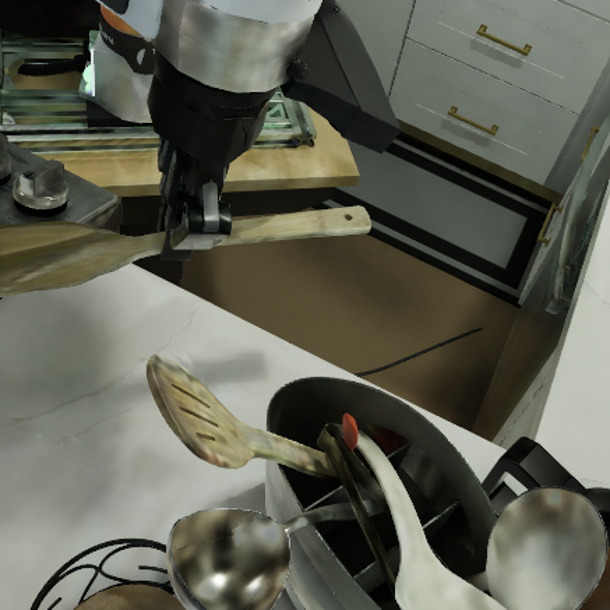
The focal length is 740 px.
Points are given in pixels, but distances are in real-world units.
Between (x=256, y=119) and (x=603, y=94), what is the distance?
5.406 ft

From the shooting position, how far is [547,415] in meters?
0.723

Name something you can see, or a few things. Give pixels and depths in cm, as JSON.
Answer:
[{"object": "steel ladle", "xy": [240, 560], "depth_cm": 43.5}, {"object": "white spoon", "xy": [464, 603], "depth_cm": 46.9}, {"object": "wooden spatula", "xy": [17, 261], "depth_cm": 53.6}]

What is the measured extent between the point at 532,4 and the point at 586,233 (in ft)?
2.797

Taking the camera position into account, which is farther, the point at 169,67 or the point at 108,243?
the point at 108,243

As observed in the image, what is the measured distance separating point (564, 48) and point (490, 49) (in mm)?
197

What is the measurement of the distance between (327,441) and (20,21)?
937 mm

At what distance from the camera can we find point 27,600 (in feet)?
1.917

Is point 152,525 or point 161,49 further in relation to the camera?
point 152,525

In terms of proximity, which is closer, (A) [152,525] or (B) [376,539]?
(B) [376,539]

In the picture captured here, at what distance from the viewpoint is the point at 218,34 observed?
377mm

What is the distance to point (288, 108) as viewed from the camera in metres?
1.198

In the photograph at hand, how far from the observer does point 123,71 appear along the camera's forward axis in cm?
104.6

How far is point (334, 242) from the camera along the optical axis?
203.1 centimetres

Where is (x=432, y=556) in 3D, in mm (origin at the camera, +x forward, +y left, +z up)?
(484, -82, -158)

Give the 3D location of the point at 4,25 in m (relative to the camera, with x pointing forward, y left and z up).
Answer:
(1.179, 0.464, 0.437)

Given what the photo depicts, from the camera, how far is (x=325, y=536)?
610mm

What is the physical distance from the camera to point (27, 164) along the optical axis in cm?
85.2
